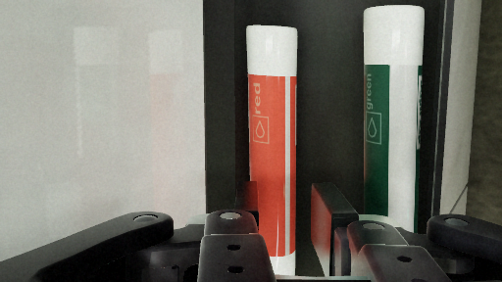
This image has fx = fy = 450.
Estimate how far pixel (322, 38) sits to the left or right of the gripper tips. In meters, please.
Right 0.013 m
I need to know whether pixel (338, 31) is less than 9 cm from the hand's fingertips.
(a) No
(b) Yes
b
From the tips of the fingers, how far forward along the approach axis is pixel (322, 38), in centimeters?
1.3 cm
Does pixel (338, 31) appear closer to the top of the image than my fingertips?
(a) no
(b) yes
b
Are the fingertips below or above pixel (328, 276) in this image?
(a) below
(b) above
b
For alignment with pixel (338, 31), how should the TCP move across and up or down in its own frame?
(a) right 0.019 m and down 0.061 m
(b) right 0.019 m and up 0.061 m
b
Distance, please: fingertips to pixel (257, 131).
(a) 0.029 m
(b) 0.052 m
a
